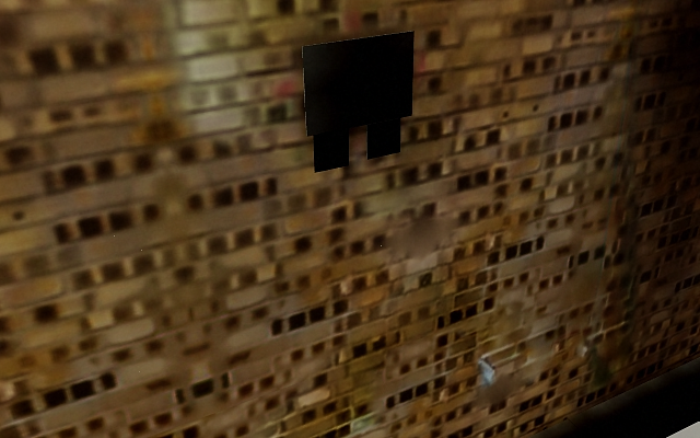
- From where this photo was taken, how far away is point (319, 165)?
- 1.64 metres
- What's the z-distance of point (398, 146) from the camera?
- 1.73 metres
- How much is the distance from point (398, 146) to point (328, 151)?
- 0.21 metres
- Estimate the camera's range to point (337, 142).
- 1.64 metres
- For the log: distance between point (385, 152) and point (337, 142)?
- 0.15 metres
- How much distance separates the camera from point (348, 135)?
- 1.64 metres
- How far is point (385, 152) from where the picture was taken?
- 1.72 metres
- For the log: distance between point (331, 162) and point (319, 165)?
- 0.03 metres
